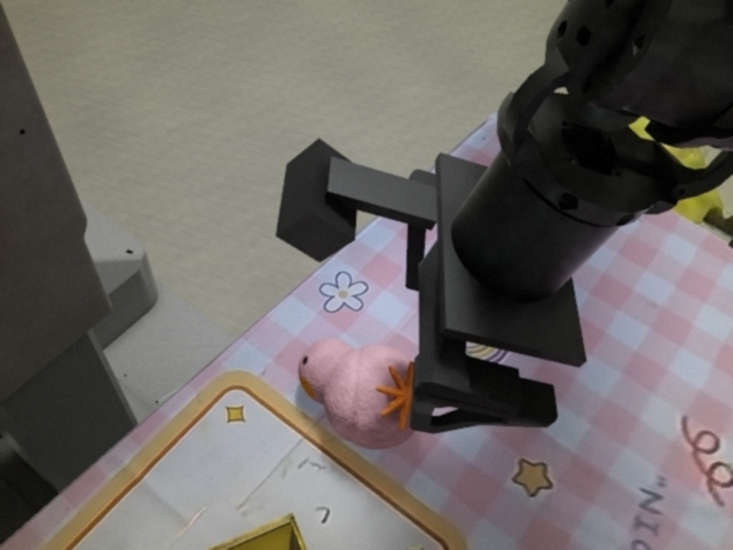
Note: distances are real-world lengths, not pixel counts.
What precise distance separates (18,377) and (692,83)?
61.8 centimetres

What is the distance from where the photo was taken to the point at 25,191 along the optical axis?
21.01 inches

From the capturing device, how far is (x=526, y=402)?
1.020 ft

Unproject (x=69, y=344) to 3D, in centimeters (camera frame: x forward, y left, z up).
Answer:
(67.8, 28.6, -6.7)

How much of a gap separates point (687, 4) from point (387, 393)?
0.911 feet

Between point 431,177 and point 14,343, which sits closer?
point 431,177

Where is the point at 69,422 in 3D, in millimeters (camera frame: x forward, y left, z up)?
(781, 330, -163)

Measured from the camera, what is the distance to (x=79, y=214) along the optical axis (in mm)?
594

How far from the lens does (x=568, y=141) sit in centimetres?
28.0

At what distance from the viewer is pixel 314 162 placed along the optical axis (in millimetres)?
292

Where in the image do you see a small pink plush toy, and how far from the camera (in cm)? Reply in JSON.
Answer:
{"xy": [348, 397], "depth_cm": 43.8}

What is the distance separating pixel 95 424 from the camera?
0.829m

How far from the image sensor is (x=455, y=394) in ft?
0.960

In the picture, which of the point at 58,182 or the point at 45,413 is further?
the point at 45,413

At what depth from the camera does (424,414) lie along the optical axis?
0.339m

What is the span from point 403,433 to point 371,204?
0.205 meters

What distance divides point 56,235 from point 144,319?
19.48 inches

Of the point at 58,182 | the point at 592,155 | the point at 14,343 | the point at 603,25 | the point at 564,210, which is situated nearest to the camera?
the point at 603,25
